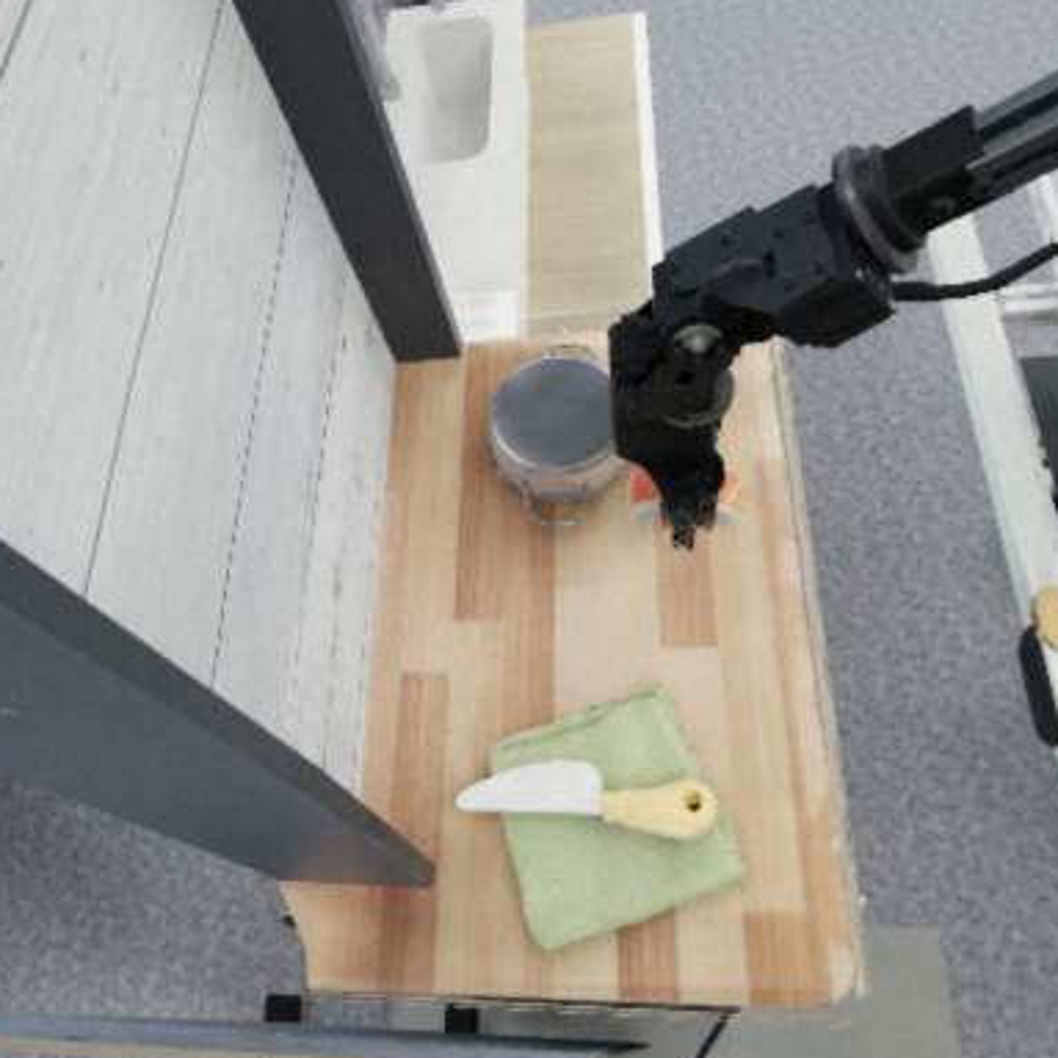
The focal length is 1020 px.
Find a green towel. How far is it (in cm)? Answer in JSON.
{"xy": [567, 860], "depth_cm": 52.3}
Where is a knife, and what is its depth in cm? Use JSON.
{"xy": [540, 794], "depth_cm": 53.7}
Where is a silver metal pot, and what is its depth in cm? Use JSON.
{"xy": [548, 457], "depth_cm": 61.6}
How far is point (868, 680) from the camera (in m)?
1.117
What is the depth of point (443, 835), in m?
0.549
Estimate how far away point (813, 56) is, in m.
1.597
